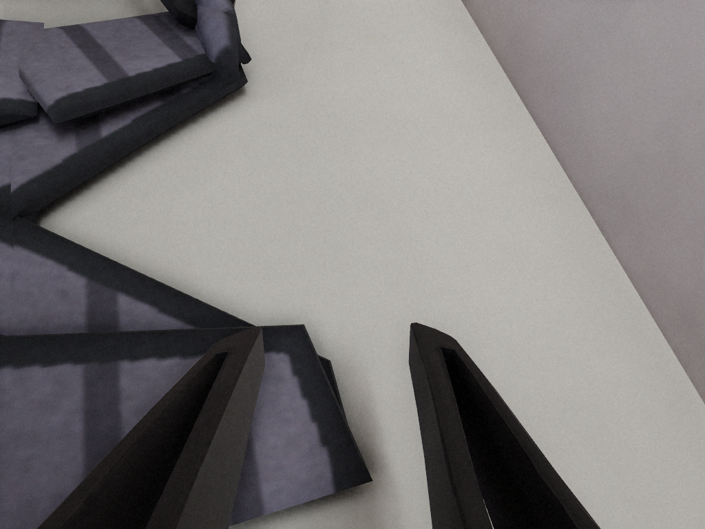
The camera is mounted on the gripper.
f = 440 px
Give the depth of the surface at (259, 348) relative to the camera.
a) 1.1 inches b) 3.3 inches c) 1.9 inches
b
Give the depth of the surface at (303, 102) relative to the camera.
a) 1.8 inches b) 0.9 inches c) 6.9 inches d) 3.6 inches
c
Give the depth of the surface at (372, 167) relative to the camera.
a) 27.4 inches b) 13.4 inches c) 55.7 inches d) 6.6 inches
d
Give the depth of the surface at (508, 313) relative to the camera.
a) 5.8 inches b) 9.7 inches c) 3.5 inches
a
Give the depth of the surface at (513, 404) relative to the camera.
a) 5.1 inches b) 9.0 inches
a
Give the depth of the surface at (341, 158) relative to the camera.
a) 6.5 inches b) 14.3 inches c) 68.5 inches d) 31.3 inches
a
